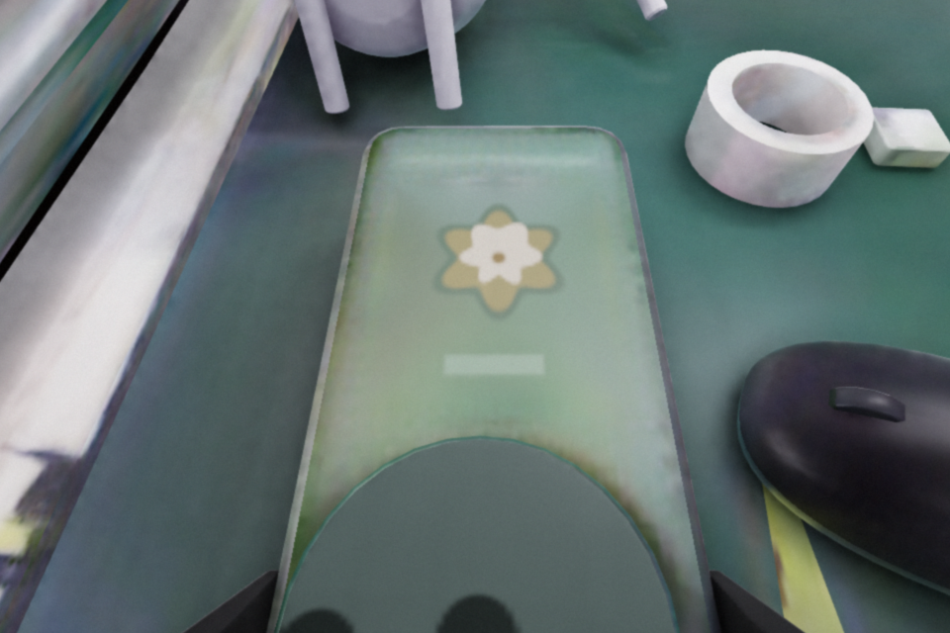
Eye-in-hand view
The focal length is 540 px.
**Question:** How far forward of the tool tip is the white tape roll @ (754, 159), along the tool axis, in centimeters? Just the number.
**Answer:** 10.3

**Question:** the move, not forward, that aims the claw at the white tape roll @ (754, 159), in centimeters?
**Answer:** right by 8.7 / up by 7.5

